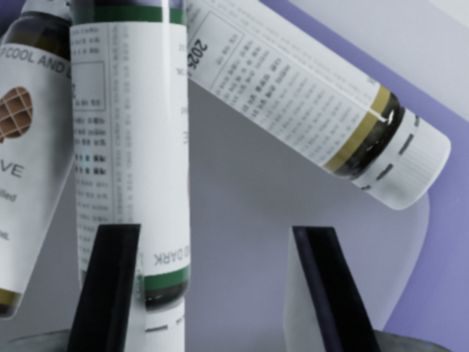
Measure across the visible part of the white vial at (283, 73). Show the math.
Physical size ≈ 2.3 cm
Edge pixels: (252, 120), (309, 36)
Apparent size = √((309 − 252)² + (120 − 36)²) = 102 px
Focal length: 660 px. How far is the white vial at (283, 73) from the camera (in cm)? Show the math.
Depth = focal length × physical size ÷ apparent size = 660 × 2.3 ÷ 102 = 14.9 cm
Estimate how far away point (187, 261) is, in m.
0.138
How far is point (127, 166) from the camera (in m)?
0.127
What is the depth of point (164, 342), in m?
0.135
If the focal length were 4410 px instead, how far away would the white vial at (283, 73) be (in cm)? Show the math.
Depth = focal length × physical size ÷ apparent size = 4410 × 2.3 ÷ 102 = 99.4 cm
